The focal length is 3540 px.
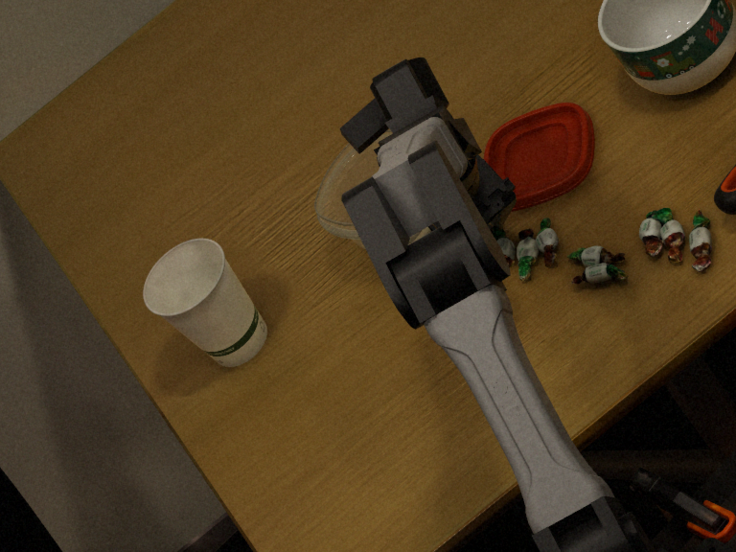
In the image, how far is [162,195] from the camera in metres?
3.63

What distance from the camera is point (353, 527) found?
3205 millimetres

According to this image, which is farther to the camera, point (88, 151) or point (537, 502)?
point (88, 151)

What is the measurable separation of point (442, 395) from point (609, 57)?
0.40 meters

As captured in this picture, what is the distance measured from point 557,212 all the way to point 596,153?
0.07 metres

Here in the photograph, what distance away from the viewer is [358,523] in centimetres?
320.5

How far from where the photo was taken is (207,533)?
13.879 ft

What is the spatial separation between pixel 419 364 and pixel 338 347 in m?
0.10

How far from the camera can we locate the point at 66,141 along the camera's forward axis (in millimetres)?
3766

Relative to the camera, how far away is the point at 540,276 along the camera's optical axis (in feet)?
10.78

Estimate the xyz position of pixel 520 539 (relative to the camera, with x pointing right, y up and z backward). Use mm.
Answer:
(150, -258, -3474)

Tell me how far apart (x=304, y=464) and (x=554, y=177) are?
361mm

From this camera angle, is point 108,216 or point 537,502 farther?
point 108,216

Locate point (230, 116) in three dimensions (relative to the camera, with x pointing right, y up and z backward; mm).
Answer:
(-142, 165, -3656)

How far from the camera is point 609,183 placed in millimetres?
3318

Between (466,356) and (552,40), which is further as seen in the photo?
(552,40)

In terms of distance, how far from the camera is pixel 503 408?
9.275 ft
